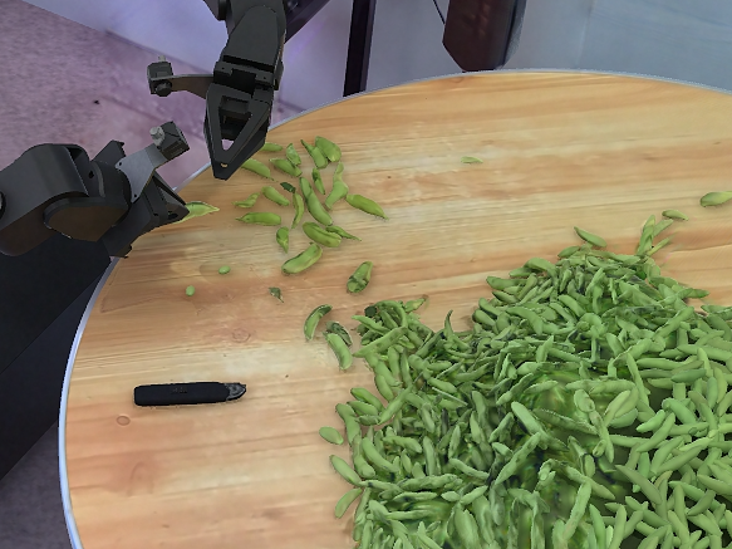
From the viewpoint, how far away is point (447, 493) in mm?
1592

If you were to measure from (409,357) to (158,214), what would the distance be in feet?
0.94

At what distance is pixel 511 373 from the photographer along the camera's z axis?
1.65 metres

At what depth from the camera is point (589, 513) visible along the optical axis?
157.6 centimetres

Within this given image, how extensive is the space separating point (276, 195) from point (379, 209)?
0.12 metres

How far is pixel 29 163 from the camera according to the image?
164.9cm

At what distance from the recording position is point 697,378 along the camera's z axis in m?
1.69

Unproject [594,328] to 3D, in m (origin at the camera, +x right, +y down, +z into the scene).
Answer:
(0.224, 0.053, 1.729)

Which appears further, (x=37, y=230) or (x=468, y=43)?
(x=468, y=43)

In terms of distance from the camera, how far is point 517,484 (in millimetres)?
1600

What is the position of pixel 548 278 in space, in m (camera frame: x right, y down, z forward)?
(0.195, 0.004, 1.889)

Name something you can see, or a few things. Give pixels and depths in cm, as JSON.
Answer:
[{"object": "pod", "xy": [354, 430], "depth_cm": 169.7}, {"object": "black utility knife", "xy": [176, 396], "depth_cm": 170.7}]

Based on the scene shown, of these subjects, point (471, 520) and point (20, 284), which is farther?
point (20, 284)

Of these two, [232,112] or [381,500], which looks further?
[232,112]

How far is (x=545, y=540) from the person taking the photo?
1569 millimetres

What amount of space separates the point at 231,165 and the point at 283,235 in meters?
0.10

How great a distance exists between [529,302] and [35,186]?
52.4 centimetres

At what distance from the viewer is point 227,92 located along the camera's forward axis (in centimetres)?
185.5
